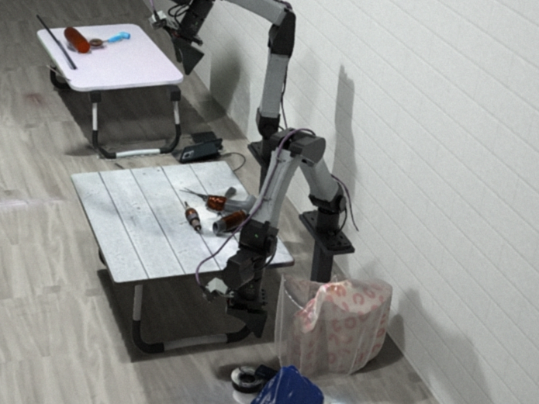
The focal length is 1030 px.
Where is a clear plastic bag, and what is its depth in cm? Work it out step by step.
Position in the image: (340, 316)
Opposite edges: (275, 323), (385, 334)
Apparent span = √((385 − 275)² + (334 − 323)²) = 111 px
Physical span ≈ 30.2 cm
Distance = focal length × physical span ÷ apparent span = 1030 × 30.2 ÷ 111 = 280.2 cm
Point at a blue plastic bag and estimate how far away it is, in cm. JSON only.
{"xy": [298, 402], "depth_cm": 252.4}
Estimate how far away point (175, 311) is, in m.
2.96
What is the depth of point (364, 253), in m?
3.02
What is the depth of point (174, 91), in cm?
370.3
